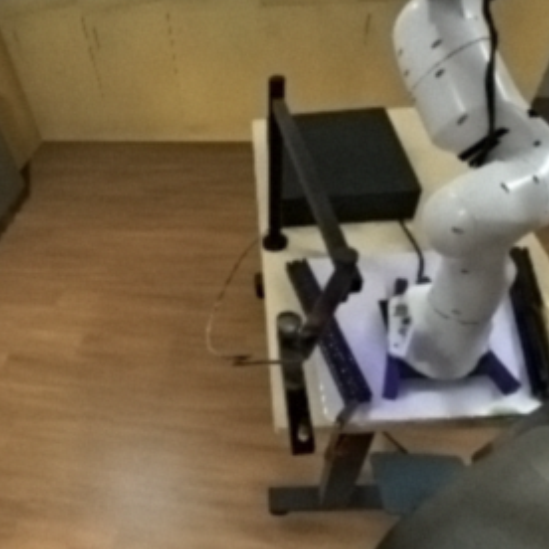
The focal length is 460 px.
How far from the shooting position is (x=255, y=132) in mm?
1678

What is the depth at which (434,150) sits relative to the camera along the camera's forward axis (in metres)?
1.573

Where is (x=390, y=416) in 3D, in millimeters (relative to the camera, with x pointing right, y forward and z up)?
(203, 848, -278)

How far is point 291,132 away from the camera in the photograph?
89.4cm

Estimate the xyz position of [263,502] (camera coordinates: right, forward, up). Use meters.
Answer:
(-0.050, 1.418, -0.775)

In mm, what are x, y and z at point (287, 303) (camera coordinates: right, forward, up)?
(14, 1080, -88)

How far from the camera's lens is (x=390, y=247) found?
123.0cm

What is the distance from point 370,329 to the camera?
3.311 ft

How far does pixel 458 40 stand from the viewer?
0.694 m

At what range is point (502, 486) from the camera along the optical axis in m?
0.245

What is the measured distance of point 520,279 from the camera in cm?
109.2

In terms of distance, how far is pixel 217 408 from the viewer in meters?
1.690
